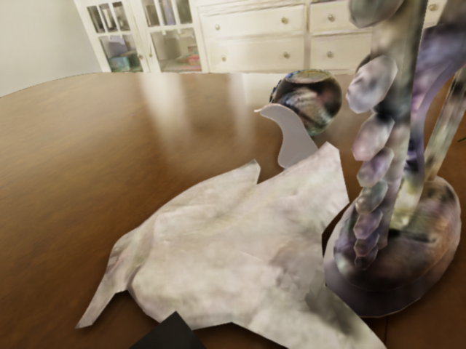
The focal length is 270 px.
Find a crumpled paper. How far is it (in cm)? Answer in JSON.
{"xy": [235, 224], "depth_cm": 15.4}
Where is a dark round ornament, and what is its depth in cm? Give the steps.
Location: (320, 97)
Endpoints: (286, 75), (335, 117)
Size in pixels = sqrt((335 - 286)^2 + (117 - 75)^2) = 65 px
Physical size ≈ 6.2 cm
Distance = focal length * physical size / size in pixels = 270 * 6.2 / 65 = 25.8 cm
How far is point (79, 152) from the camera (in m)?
0.322
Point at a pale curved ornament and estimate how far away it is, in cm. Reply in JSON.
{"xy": [290, 151], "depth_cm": 21.4}
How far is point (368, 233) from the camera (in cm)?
10.0
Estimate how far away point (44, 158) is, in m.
0.323
